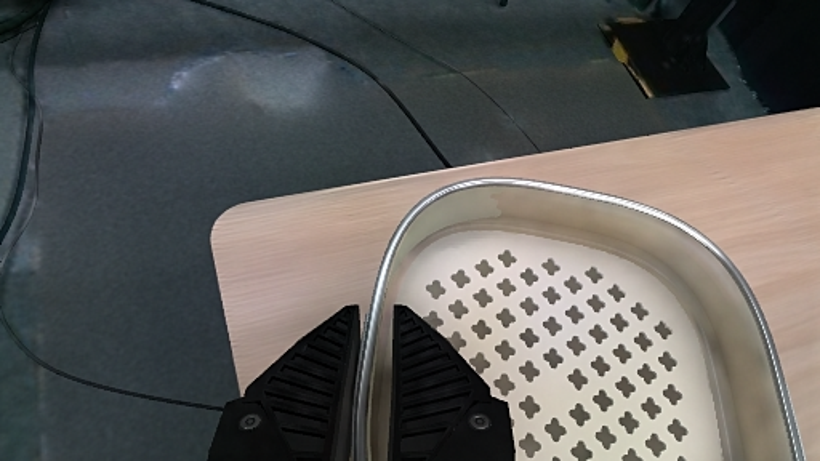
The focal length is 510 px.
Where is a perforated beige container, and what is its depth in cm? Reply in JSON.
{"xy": [747, 416], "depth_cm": 18.3}
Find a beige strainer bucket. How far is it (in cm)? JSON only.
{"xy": [447, 210], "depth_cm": 19.7}
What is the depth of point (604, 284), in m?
0.210
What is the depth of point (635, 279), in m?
0.214
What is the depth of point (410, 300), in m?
0.191
